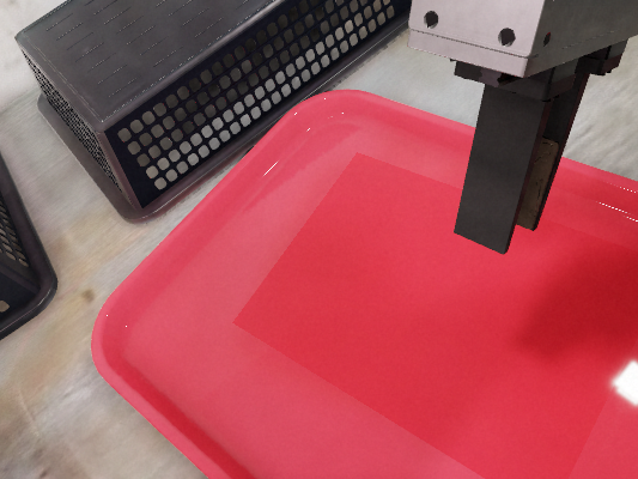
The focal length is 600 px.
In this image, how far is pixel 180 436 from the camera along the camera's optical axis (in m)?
0.413

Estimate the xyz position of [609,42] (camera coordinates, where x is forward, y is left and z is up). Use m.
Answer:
(0.235, -0.112, 0.076)

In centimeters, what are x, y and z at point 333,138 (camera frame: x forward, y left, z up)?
(57.4, -1.4, 9.6)

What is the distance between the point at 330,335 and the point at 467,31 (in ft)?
0.975

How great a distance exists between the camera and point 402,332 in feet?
1.439

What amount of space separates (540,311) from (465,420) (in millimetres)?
95

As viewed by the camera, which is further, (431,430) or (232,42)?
(232,42)

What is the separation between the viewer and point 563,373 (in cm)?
39.4

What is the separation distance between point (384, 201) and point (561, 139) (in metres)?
0.248

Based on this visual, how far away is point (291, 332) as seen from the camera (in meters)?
0.461

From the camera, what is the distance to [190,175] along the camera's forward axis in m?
0.581

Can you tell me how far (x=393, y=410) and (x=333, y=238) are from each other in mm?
155

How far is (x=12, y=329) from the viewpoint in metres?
0.532

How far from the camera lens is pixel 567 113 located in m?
0.266

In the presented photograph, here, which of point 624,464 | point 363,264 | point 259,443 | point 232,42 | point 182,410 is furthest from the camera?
point 232,42

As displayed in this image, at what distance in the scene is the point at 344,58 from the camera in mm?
624

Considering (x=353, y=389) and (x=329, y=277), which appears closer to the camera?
(x=353, y=389)
